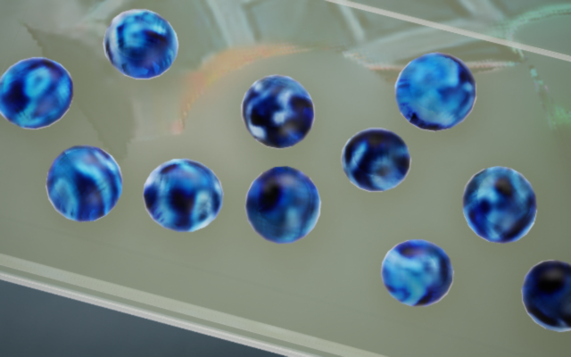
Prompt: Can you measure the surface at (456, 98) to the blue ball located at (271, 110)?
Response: About 6.9 centimetres.

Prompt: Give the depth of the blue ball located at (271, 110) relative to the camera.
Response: About 34.9 centimetres.

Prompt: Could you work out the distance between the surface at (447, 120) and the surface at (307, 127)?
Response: About 5.2 centimetres.

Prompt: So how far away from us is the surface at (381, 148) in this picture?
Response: About 34.5 centimetres.

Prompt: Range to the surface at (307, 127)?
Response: About 35.3 centimetres.

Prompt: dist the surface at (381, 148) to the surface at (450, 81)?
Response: About 3.8 centimetres.

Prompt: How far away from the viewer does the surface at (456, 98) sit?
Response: About 35.4 centimetres.

